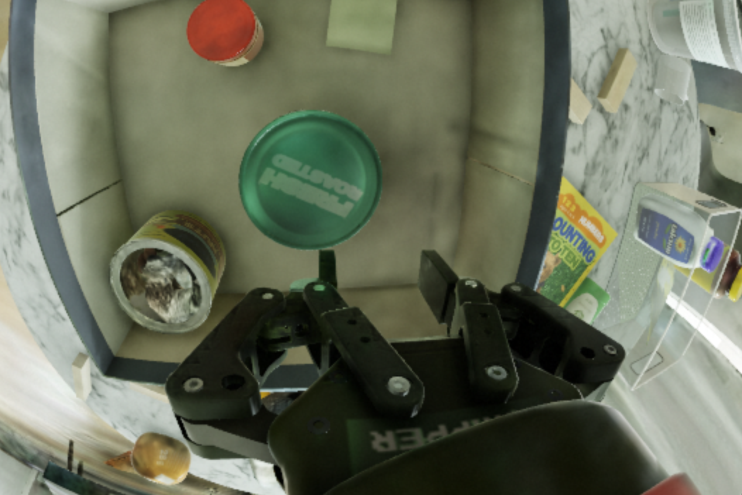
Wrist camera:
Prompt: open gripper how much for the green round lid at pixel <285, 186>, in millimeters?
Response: 86 millimeters

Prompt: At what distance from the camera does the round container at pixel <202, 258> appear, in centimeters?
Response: 23.3 centimeters

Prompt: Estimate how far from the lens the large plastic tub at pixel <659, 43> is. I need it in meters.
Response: 0.217 meters

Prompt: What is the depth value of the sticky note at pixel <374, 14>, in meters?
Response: 0.216 meters

